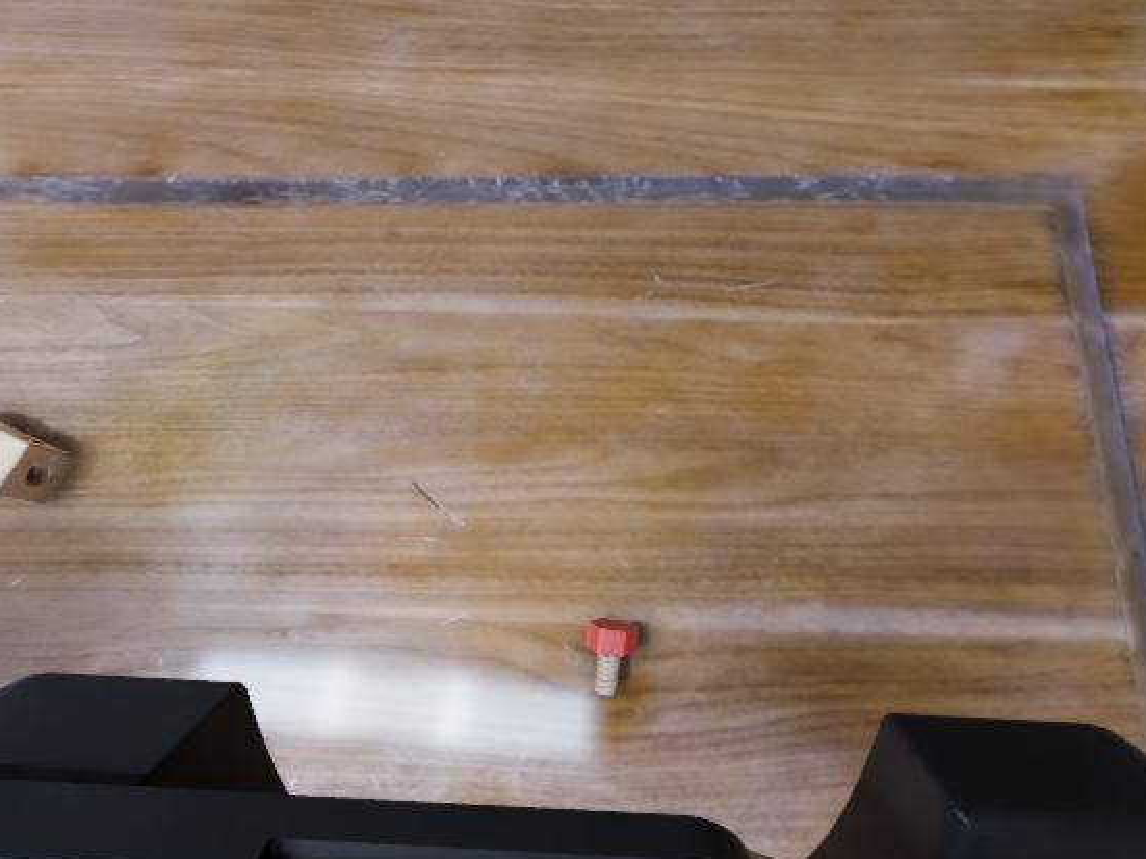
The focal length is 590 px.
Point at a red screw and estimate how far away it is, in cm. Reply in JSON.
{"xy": [614, 637], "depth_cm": 28.2}
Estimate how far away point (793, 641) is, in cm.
30.3
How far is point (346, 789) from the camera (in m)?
0.287
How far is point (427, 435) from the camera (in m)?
0.334
